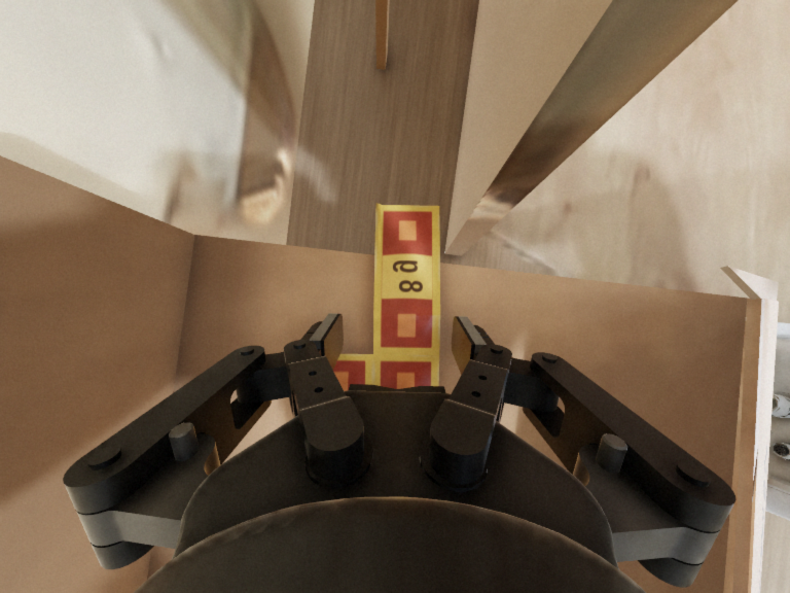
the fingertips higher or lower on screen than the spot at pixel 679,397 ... higher
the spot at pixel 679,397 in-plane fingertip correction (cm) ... right: 17.8 / down: 4.7
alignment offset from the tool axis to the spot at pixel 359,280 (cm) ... left: 2.4 / up: 2.4
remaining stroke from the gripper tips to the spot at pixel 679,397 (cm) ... 0.5
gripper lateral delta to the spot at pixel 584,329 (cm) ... right: 11.8
